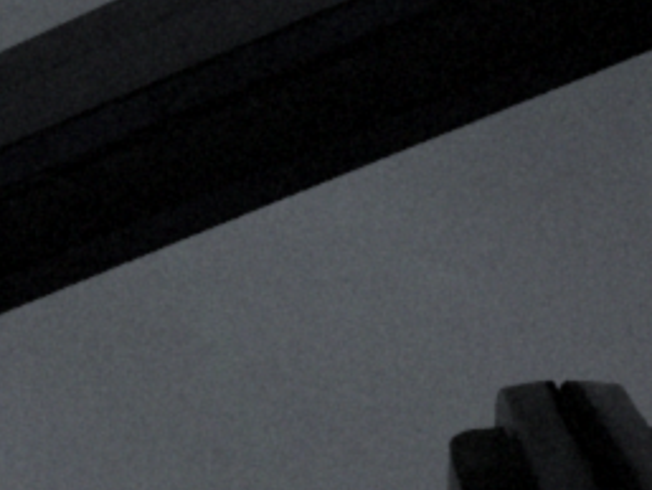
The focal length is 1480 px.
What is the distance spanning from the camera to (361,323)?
1.348 feet

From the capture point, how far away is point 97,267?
158 millimetres

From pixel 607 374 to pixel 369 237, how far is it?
0.261ft

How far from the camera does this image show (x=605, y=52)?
0.499 feet

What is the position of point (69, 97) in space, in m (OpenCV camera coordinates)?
(-0.028, -0.016, 0.160)

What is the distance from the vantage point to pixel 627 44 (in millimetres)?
152

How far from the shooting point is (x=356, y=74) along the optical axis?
0.169 m

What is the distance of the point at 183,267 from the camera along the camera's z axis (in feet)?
1.316

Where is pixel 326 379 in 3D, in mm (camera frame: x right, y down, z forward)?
(0, 37, 418)

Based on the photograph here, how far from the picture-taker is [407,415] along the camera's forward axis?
42.4 cm

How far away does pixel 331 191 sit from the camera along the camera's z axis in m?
0.394

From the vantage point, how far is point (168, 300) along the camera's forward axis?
40.5 centimetres

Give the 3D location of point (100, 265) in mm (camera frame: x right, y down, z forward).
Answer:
(-24, 2, 158)
